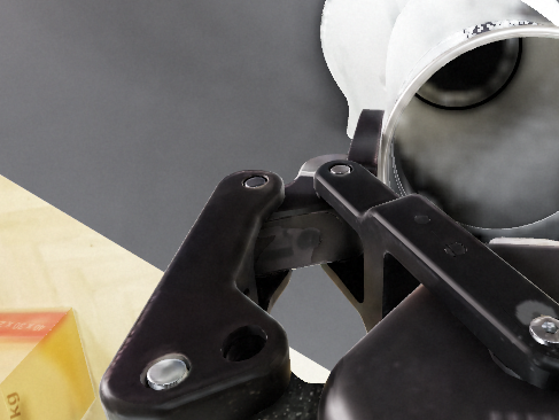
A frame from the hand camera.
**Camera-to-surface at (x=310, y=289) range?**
0.492 metres.

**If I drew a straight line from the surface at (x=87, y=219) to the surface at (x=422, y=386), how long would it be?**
0.476 metres.

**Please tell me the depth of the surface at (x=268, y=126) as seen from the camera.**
0.428 metres.

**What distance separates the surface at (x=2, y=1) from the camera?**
0.431 metres.

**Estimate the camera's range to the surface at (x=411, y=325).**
0.076 metres.

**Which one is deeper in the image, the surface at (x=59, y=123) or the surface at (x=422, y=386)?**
The surface at (x=59, y=123).

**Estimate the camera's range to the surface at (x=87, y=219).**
0.507 metres.

